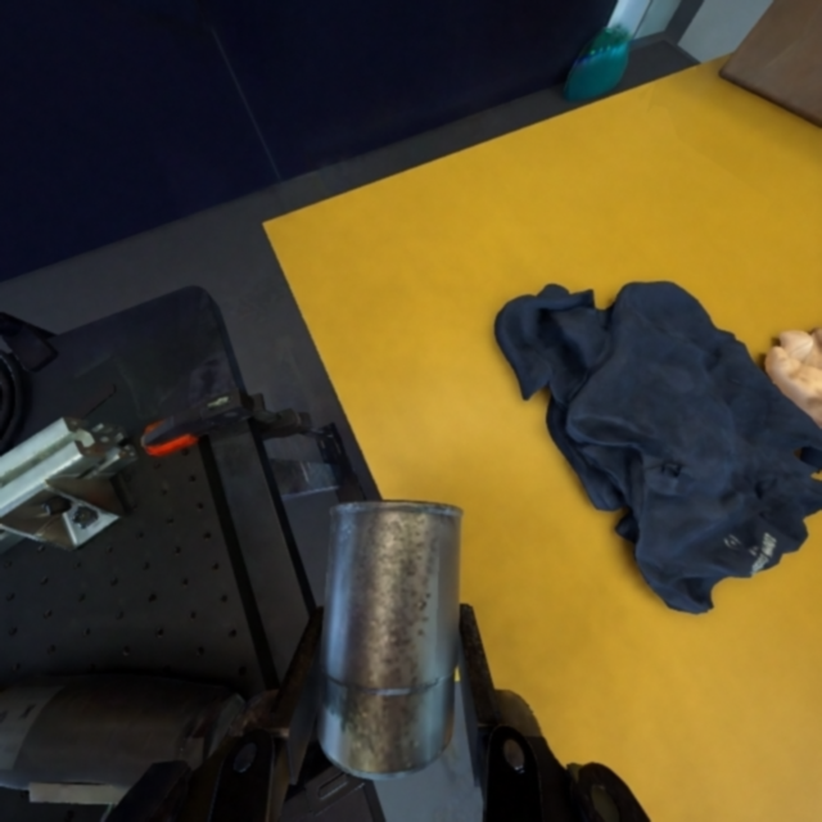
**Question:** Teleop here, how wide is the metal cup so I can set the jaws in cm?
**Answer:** 4.8 cm.

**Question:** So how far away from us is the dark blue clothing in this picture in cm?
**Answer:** 19.9 cm.

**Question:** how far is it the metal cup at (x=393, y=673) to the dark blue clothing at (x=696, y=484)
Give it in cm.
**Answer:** 27.3 cm.

